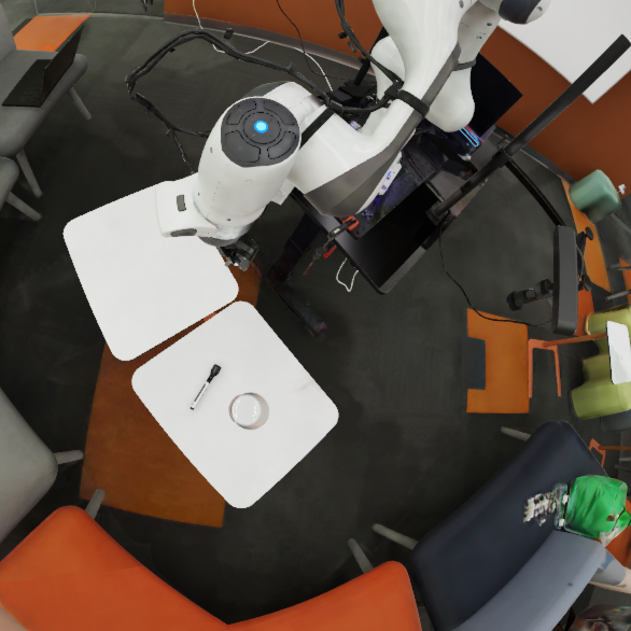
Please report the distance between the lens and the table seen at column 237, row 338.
about 81.8cm
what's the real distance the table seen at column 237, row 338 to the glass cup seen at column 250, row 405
about 16.4cm
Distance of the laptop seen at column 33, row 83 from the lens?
about 88.8cm
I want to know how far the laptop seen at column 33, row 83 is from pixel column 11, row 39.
about 50.1cm
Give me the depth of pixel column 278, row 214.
about 165.7cm
